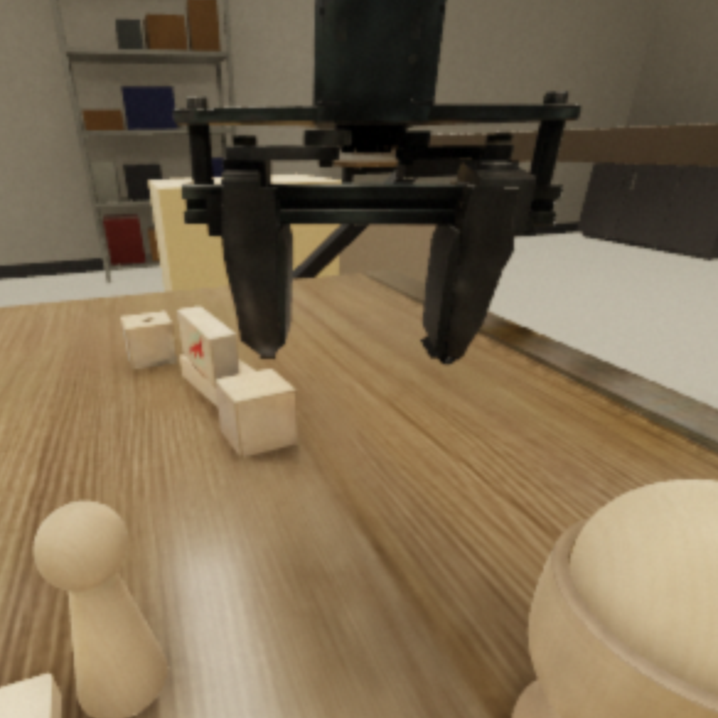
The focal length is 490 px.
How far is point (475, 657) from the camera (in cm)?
14.2
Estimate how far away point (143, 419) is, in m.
0.270
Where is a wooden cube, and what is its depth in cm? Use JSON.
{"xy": [274, 414], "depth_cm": 23.1}
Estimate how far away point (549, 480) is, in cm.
21.5
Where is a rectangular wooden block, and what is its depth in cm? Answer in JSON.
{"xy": [220, 340], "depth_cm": 25.7}
